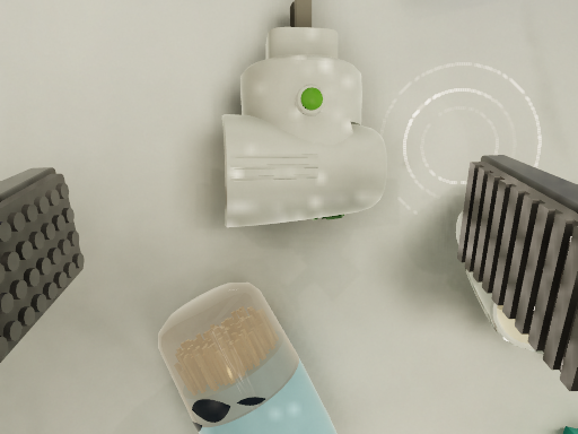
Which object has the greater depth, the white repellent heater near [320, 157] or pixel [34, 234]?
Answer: The white repellent heater near [320, 157].
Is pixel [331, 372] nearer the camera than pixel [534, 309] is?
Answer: No.
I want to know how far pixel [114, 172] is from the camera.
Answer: Approx. 17.7 centimetres.
